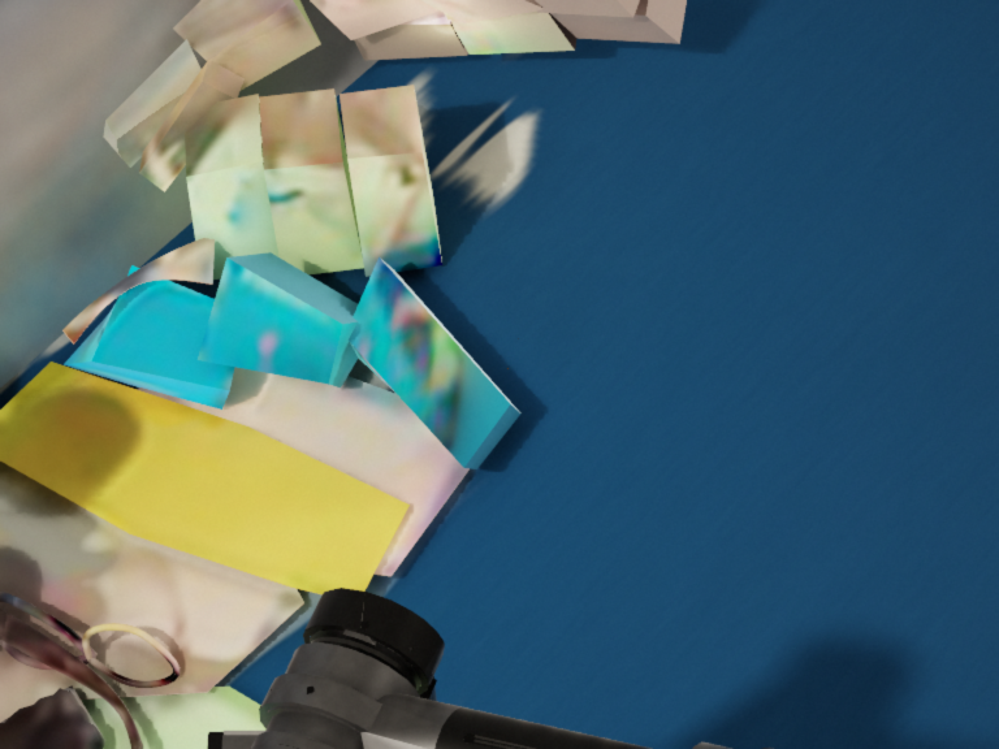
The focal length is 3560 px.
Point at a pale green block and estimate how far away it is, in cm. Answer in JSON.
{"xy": [376, 135], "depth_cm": 191.2}
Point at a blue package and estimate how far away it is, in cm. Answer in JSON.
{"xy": [444, 382], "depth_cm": 185.0}
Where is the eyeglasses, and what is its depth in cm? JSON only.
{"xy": [34, 649], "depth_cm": 175.5}
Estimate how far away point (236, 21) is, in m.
1.922
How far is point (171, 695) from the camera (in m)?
1.749
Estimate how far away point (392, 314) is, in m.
1.886
